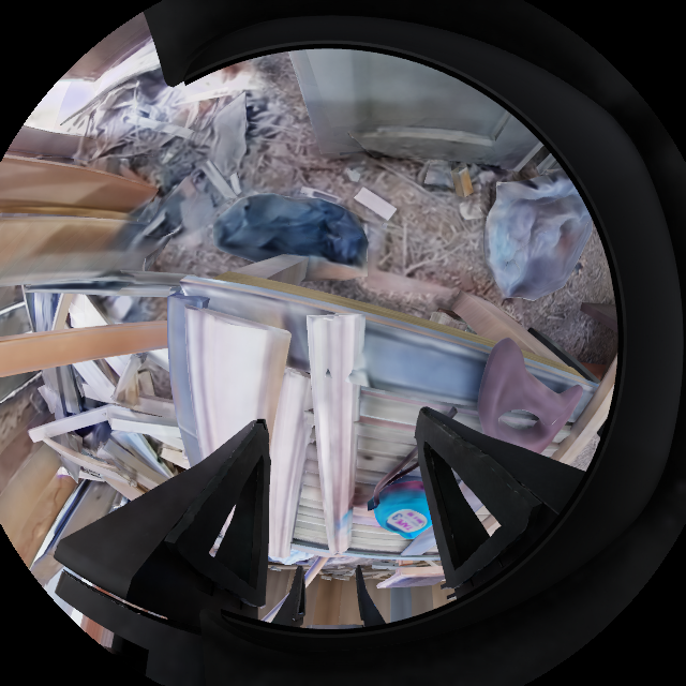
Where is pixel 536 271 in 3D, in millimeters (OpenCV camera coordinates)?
(388, -143, 424)

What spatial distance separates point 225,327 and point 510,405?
186 millimetres

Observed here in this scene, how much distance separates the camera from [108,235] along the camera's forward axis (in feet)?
1.015

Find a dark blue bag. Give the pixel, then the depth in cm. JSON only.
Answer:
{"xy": [340, 234], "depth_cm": 44.3}

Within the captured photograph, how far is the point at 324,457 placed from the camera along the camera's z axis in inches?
7.59

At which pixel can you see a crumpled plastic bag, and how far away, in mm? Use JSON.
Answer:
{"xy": [542, 250], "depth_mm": 409}

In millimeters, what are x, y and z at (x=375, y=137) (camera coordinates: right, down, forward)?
(49, -306, 314)

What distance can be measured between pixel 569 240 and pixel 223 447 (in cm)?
63.3

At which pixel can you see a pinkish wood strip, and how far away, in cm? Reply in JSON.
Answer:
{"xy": [338, 444], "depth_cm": 18.8}

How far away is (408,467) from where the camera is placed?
0.200 metres

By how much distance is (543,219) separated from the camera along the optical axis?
0.381 m

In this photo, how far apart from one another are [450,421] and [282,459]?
0.549 feet

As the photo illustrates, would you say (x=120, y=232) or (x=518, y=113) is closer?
(x=518, y=113)

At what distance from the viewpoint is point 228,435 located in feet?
0.607

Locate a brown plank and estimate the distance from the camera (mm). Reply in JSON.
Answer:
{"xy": [93, 251], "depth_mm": 267}

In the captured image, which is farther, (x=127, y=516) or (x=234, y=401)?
(x=234, y=401)

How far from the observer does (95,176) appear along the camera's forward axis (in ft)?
0.870

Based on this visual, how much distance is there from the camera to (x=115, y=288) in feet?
0.942

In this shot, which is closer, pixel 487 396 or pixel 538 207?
pixel 487 396

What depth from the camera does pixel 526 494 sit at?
36mm

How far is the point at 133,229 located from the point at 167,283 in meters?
0.210
